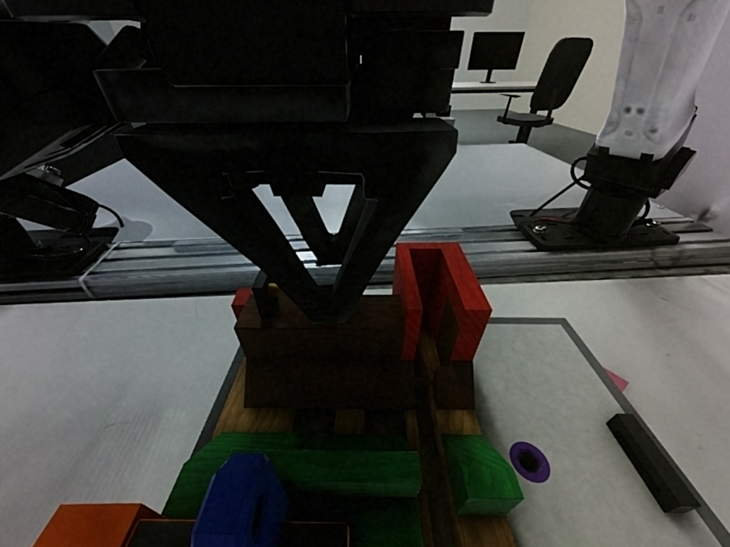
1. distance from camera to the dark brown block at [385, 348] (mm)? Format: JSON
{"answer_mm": 135}
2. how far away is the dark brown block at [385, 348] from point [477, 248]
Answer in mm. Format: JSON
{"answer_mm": 306}
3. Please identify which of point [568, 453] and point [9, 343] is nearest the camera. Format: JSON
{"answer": "point [568, 453]"}
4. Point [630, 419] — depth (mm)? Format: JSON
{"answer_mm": 134}
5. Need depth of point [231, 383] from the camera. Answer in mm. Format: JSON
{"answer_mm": 159}
